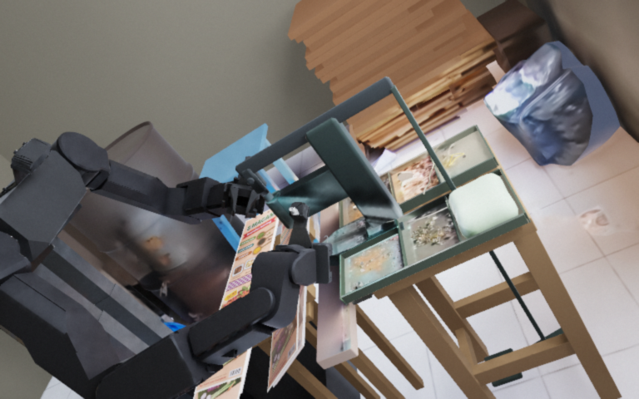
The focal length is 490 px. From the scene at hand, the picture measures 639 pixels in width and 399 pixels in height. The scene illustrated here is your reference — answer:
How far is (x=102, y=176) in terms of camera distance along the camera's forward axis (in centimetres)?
122.7

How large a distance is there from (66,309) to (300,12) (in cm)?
195.3

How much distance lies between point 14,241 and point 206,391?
46.4 centimetres

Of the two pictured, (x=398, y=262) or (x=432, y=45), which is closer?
(x=398, y=262)

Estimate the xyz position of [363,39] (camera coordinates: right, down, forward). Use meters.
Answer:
(0.196, -0.719, 2.206)

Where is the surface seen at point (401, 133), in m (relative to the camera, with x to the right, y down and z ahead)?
(0.417, -0.337, 2.504)

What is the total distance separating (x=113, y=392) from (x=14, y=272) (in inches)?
11.32

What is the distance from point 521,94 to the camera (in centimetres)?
199.3

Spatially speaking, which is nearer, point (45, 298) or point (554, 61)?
point (45, 298)

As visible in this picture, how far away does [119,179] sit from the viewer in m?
1.27

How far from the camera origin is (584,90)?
67.88 inches

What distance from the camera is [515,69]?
2056mm

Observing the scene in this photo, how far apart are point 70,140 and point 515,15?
2.02m

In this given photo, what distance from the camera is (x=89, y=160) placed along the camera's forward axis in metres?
1.19

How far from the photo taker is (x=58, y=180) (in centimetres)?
107.7

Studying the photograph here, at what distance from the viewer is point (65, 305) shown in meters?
0.82

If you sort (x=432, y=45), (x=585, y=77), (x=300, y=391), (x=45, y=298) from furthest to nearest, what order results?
(x=432, y=45) → (x=585, y=77) → (x=300, y=391) → (x=45, y=298)

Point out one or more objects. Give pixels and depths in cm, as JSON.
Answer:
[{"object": "dark green metal press", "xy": [342, 165], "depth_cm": 93.8}, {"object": "white paper scrap", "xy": [385, 158], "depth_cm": 256.9}]
